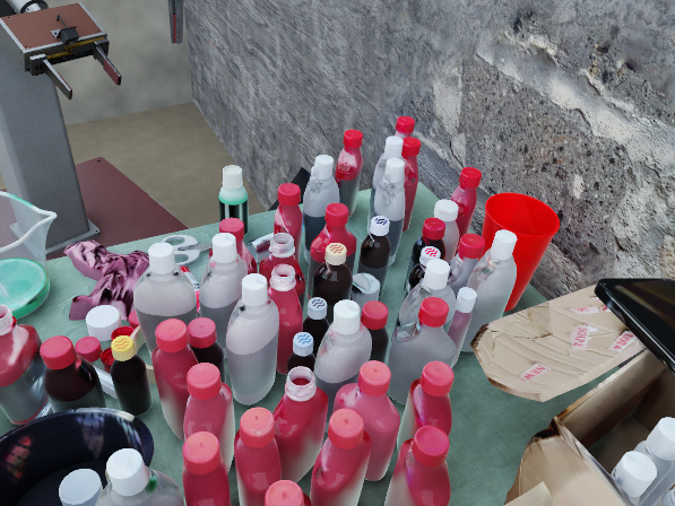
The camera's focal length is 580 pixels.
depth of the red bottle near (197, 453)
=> 48.0 cm
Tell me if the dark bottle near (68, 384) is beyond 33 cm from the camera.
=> yes
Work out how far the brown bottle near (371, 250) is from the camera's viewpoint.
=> 79.9 cm
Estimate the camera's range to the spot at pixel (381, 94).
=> 128.1 cm
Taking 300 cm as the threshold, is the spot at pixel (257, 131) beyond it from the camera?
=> no
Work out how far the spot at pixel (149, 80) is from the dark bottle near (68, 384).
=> 242.6 cm
